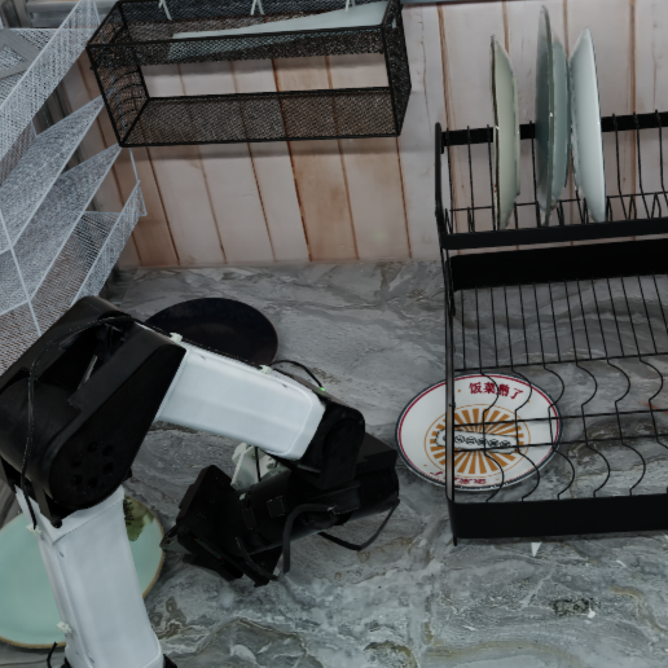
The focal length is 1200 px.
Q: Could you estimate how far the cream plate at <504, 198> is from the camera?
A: 1.14 meters from the camera.
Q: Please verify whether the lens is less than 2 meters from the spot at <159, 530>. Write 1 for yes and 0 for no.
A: 1
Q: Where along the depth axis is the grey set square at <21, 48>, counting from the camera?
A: About 1.32 meters from the camera.
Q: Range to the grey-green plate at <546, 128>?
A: Roughly 1.27 meters.
